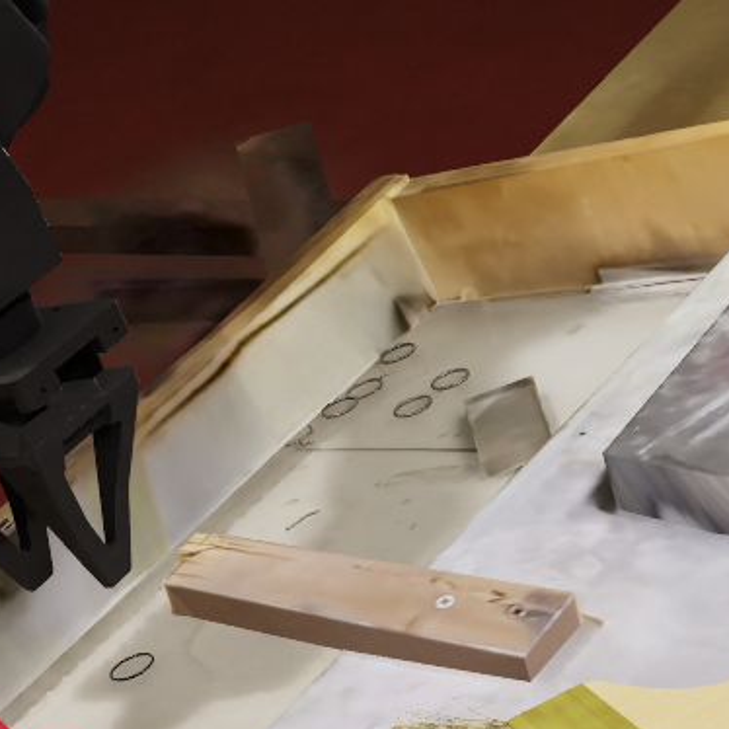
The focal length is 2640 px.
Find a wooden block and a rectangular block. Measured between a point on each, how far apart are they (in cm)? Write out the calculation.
Wooden block: pixel (269, 591), depth ≈ 77.9 cm
Rectangular block: pixel (511, 410), depth ≈ 109.2 cm
Offset in the image plane ≈ 12.5 cm
Depth offset = 109.2 - 77.9 = 31.3 cm
Distance = √(offset in the image plane² + depth offset²) = √(12.5² + 31.3²) = 33.7 cm
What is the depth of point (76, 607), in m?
1.085
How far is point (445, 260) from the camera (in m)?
1.245
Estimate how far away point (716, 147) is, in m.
1.115
